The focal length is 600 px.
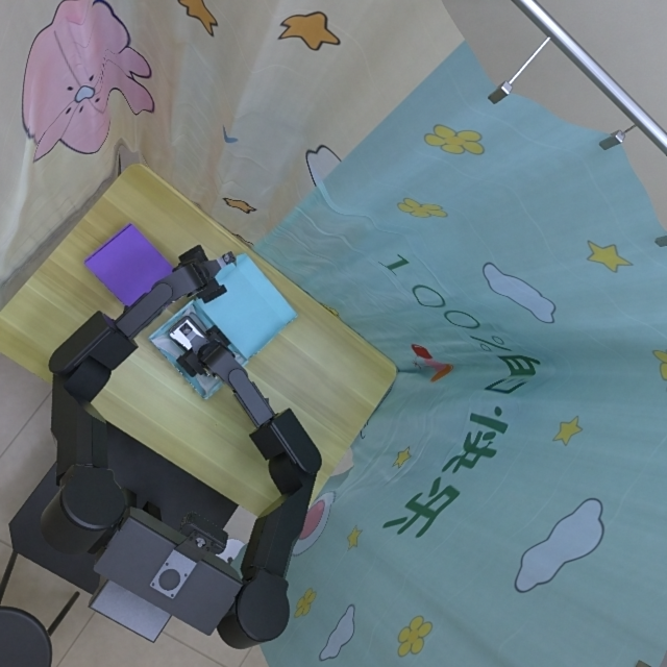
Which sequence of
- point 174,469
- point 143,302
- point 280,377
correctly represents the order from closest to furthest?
point 143,302 → point 280,377 → point 174,469

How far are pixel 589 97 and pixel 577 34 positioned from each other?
222 millimetres

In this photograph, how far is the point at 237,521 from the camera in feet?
7.882

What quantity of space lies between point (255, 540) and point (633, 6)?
160.5 centimetres

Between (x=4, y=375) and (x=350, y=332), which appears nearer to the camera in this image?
(x=350, y=332)

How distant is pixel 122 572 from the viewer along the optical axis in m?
1.112

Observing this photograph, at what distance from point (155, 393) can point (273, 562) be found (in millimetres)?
587

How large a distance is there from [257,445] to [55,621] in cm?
108.9

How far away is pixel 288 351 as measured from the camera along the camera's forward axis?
174.2cm

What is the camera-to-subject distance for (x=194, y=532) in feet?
3.635

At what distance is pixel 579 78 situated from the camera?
1.821 m

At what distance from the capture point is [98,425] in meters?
1.256

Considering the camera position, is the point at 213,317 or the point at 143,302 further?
the point at 213,317

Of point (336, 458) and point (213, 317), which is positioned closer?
point (213, 317)

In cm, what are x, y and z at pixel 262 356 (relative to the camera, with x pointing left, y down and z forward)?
(20.4, 6.7, 171.7)

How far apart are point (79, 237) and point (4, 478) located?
108.8 centimetres

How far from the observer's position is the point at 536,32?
177.1 centimetres

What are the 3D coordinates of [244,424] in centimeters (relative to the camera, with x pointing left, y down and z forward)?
(25.0, 25.6, 169.2)

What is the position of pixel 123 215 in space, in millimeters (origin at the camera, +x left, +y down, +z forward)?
(564, -318, 1618)

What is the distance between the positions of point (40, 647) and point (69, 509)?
0.984 meters

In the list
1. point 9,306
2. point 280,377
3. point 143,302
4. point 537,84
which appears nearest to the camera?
point 143,302

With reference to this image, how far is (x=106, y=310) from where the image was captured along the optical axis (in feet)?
5.226

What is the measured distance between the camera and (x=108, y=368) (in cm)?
139.7
